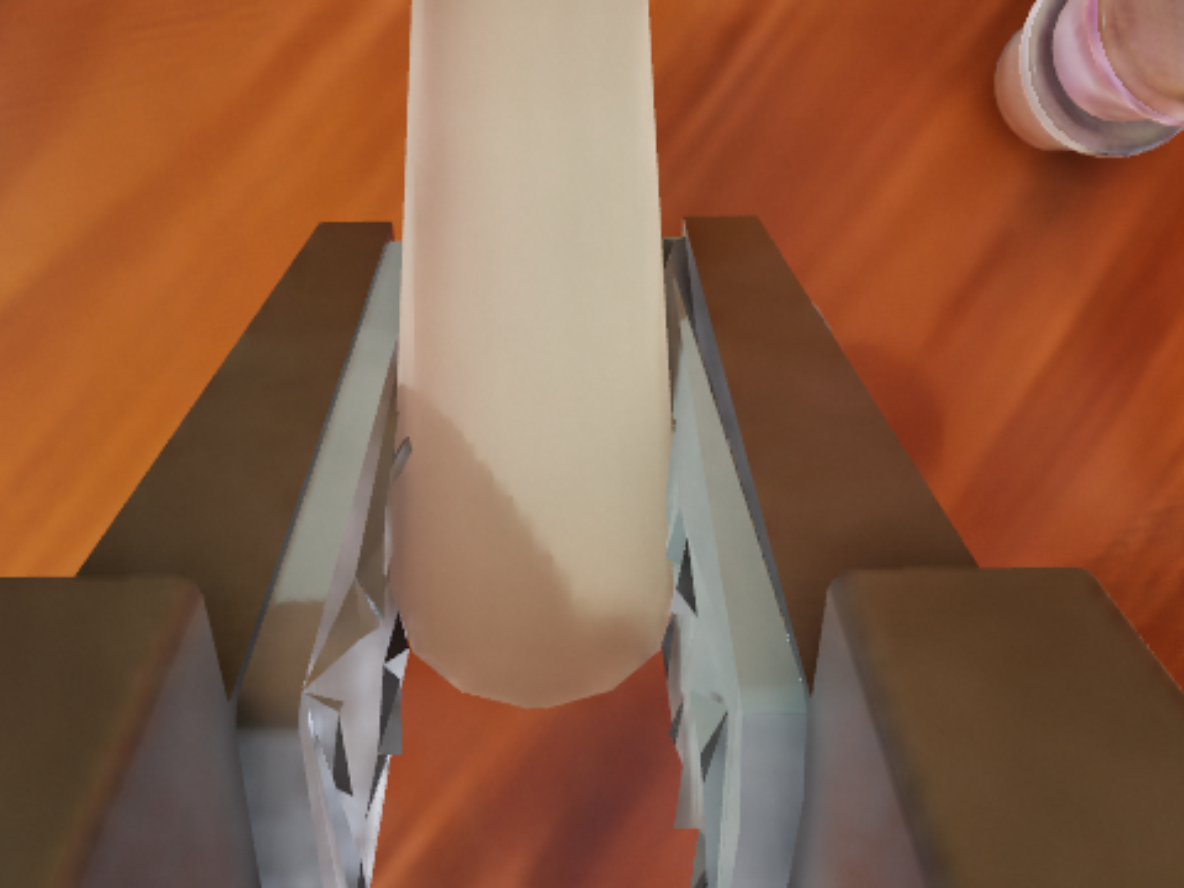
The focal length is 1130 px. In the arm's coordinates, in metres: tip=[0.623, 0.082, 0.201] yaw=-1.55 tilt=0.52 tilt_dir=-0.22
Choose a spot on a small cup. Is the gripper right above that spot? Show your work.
Small cup: at (1042, 117)
Going straight down, the gripper lands at: (449, 369)
Gap right in the image ≈ 0.124 m
Gap up in the image ≈ 0.051 m
Image right, in the arm's axes = (cos(yaw), sin(yaw)) = (cos(-1.55), sin(-1.55)) = (0.021, -1.000)
Image up, in the arm's axes = (-sin(yaw), cos(yaw)) = (1.000, 0.021)
Move = gap right · image right + gap up · image up = 0.124 · (0.021, -1.000) + 0.051 · (1.000, 0.021) = (0.054, -0.123) m
New position = tip + move = (0.623, 0.082) + (0.054, -0.123) = (0.677, -0.041) m
Distance to move = √(0.054² + (-0.123)²) = 0.134 m
Lined up (within 0.02 m)? 0.134 ≥ 0.02, so no
